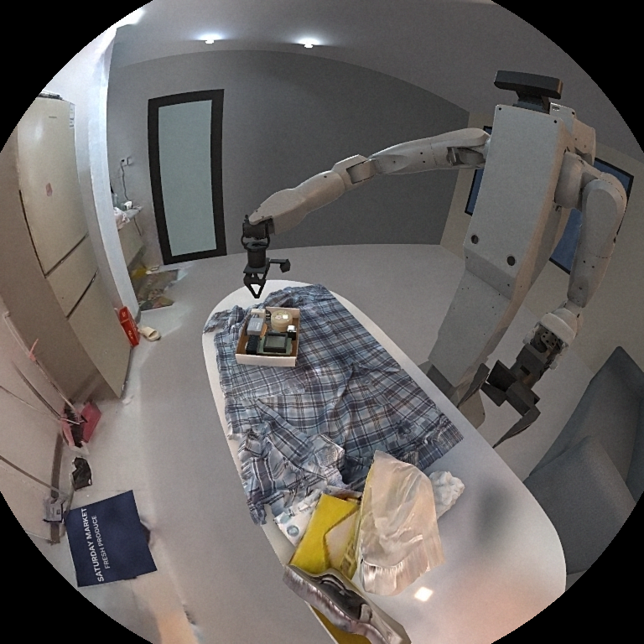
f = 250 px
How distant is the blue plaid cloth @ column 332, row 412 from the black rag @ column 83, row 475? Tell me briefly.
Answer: Best guess: 60.8 inches.
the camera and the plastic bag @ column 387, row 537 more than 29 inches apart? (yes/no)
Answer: No
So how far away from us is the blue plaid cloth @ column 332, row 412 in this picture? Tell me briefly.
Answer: It's 24.2 inches away.
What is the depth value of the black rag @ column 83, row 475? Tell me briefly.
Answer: 30.1 inches or so.
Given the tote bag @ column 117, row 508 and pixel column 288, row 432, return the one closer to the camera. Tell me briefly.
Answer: Pixel column 288, row 432 is closer.
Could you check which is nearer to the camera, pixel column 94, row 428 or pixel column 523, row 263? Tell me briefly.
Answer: pixel column 523, row 263
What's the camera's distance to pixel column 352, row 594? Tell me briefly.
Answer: Roughly 9.1 inches from the viewpoint.
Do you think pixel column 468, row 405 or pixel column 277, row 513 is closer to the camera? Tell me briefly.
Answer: Pixel column 277, row 513, it seems.
